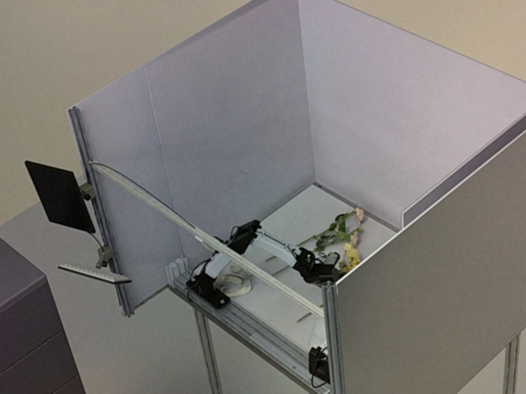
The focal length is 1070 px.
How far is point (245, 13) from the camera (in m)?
3.934
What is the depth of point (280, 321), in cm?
409.0
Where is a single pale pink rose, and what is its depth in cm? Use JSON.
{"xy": [358, 212], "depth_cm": 441.6}
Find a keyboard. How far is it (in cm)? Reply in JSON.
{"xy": [111, 276], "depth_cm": 383.9}
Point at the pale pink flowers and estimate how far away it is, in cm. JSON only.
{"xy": [342, 226], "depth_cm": 438.0}
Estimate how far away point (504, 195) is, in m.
3.338
